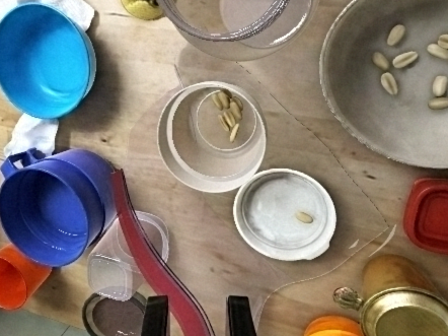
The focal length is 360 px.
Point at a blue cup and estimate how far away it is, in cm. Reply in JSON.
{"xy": [100, 169], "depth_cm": 38.5}
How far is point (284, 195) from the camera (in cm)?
35.3
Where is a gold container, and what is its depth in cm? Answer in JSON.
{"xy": [396, 281], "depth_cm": 29.5}
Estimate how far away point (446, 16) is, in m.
0.276
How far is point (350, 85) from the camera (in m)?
0.304
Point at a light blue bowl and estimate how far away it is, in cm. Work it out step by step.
Location: (42, 77)
Endpoints: (1, 19), (82, 100)
Span in the image = sqrt((82 - 1)**2 + (100 - 19)**2) = 115 px
True span ~ 11.7 cm
Depth = focal length * true span / span in the image = 360 * 11.7 / 115 = 36.6 cm
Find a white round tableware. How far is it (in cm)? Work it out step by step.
Location: (275, 209)
Endpoints: (235, 197), (334, 231)
Span in the image = sqrt((334 - 235)**2 + (231 - 197)**2) = 105 px
True span ~ 9.7 cm
Depth = focal length * true span / span in the image = 360 * 9.7 / 105 = 33.3 cm
